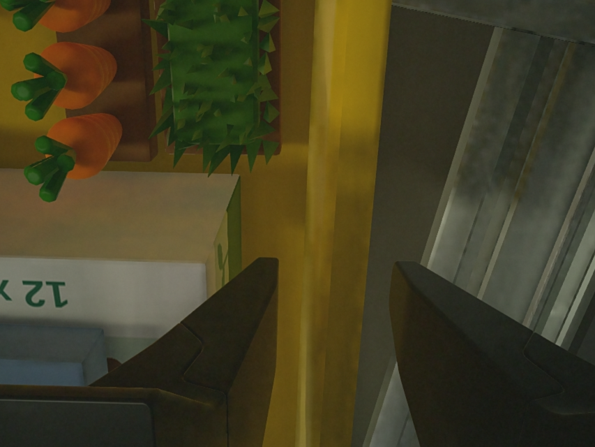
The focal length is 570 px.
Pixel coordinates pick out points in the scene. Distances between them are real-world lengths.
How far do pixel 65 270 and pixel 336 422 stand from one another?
58 mm

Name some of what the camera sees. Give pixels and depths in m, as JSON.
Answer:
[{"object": "toy carrots", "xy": [118, 56], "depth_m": 0.139}, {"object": "toy turf", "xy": [210, 96], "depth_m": 0.129}]

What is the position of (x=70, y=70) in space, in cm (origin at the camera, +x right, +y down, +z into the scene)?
(-4.7, -3.2, 11.6)

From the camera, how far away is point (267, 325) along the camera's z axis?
0.087m

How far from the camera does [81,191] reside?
0.142 meters

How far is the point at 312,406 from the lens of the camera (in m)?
0.090

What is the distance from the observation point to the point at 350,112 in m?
0.070

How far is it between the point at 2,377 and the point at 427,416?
0.244 feet

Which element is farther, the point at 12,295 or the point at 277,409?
the point at 277,409

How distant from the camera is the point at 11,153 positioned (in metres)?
0.159

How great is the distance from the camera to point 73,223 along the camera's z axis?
12.2cm

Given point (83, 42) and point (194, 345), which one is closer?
point (194, 345)

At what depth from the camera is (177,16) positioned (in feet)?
0.401

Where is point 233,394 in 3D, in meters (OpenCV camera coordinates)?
(-0.007, 0.019, 0.063)

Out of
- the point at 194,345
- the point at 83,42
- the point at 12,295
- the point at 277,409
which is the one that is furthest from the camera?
the point at 277,409

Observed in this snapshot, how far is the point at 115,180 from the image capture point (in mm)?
151

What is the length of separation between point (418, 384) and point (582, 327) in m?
0.115

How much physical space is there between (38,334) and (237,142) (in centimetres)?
6.0
